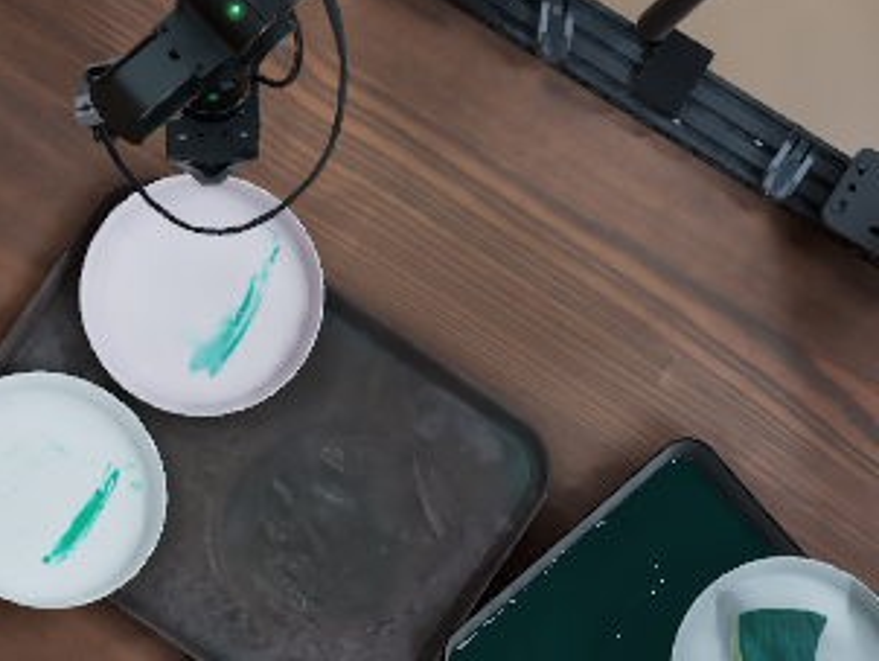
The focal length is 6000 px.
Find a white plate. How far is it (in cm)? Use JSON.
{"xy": [91, 511], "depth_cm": 452.7}
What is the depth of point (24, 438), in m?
4.539
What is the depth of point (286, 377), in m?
4.543
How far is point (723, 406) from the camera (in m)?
4.593
